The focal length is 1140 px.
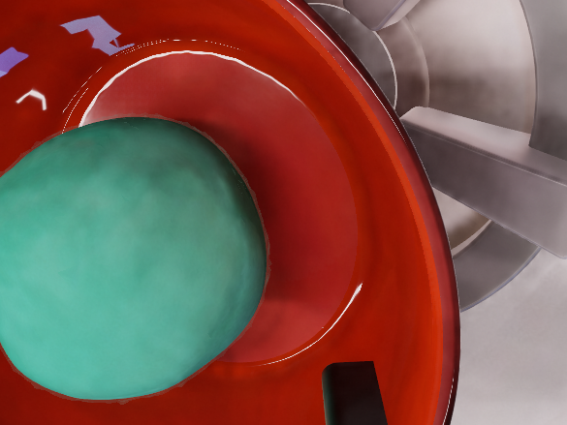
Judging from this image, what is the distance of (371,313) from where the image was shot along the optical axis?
0.27m

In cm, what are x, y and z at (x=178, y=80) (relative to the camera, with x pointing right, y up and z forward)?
(-2.5, 3.2, 27.5)

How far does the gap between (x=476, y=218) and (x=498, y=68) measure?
3.8cm

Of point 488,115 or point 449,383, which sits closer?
point 449,383

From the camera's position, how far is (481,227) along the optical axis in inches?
11.06

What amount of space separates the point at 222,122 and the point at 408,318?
66 millimetres

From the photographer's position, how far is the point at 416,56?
0.867 ft

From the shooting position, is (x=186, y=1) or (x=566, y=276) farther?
(x=566, y=276)

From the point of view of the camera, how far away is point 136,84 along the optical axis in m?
0.28

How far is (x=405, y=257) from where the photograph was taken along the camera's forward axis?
9.81 inches

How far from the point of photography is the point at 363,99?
200 mm

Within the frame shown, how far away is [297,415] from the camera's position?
279 millimetres

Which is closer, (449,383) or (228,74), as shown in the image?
(449,383)

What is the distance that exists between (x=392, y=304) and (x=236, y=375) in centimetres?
5.6

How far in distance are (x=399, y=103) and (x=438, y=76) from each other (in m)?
0.01

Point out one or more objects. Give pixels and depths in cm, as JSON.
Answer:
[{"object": "green plushie", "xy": [72, 291], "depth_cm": 23.5}]

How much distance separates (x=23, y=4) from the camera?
0.853 ft

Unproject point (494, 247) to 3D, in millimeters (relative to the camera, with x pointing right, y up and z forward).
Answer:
(50, -8, 271)
